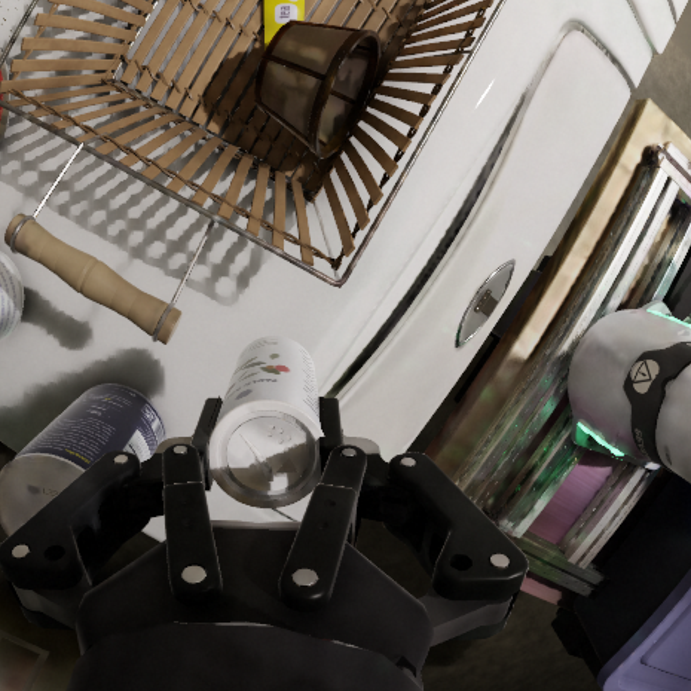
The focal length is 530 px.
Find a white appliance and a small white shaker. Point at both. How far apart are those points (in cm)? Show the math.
White appliance: at (566, 82), depth ≈ 39.2 cm
Small white shaker: at (259, 458), depth ≈ 17.6 cm
Difference in the image plane ≈ 35.6 cm
Depth difference = 39.2 - 17.6 = 21.6 cm
Total distance = √(difference in the image plane² + depth difference²) = √(35.6² + 21.6²) = 41.6 cm
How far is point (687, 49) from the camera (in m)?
1.185
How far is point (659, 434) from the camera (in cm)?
37.0
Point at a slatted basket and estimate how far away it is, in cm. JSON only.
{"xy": [78, 274], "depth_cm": 25.4}
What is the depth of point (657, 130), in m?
0.507
